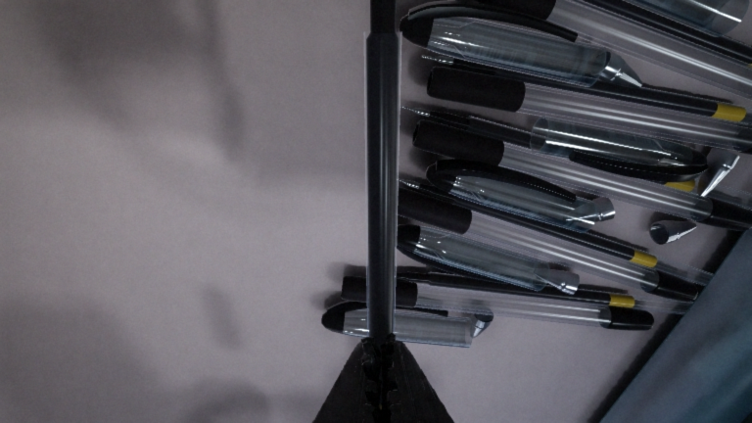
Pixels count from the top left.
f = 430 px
### To grab the clear pen barrel at 594,18, do I steer left or right?
Right

### how far ahead along the gripper direction is the pen cap at 447,26
[cm]
6.0 cm

### Determine the lateral and vertical displacement of the end effector required to align it with the pen cap at 447,26 in the gripper frame. [cm]
1.9 cm right; 6.5 cm up

### Along the approach axis, how far is the clear pen barrel at 594,18 ahead of the jaws, in cm?
6.1 cm

